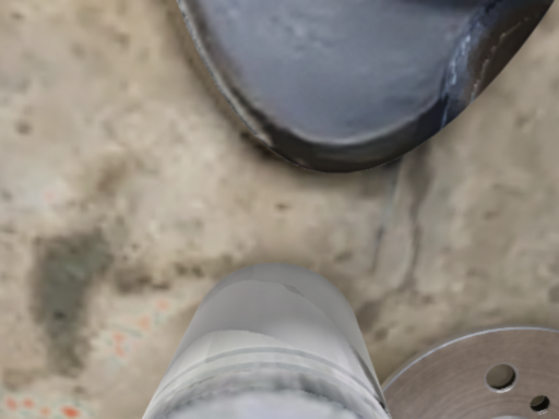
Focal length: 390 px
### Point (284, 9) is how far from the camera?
About 10 cm

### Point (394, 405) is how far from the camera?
About 13 cm

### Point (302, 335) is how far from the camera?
About 8 cm

